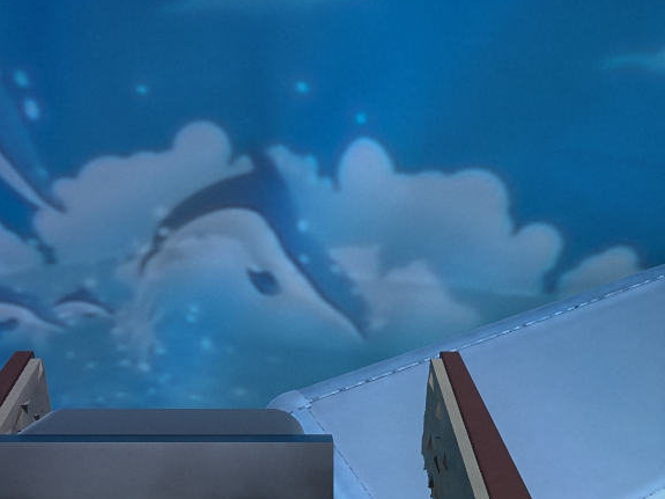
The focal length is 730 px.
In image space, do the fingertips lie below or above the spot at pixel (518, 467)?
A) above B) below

A) above

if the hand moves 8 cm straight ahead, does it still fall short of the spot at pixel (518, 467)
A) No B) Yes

A) No

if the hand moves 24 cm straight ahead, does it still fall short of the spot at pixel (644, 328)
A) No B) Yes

A) No

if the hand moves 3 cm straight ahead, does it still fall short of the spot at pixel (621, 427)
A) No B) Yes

B) Yes

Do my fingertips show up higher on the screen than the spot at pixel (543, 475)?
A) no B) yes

B) yes

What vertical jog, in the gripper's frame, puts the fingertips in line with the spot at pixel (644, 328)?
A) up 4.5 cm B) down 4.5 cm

B) down 4.5 cm

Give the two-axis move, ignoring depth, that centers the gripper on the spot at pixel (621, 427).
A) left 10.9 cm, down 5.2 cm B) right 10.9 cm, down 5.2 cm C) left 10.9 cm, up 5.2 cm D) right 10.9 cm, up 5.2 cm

B) right 10.9 cm, down 5.2 cm

